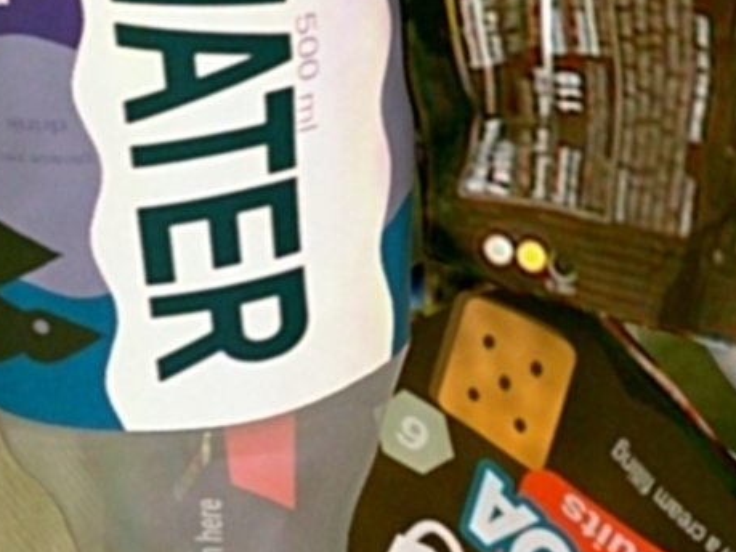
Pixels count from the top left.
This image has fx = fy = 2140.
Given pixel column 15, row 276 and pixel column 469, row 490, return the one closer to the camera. Closer: pixel column 15, row 276
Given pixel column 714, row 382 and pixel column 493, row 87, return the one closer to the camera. Closer: pixel column 493, row 87
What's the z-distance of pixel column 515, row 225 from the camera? Roughly 0.330 m from the viewpoint.
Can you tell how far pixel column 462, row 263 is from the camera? About 0.336 m.
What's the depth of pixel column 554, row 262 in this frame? 0.328 m or so.
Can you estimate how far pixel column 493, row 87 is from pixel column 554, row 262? 0.029 m
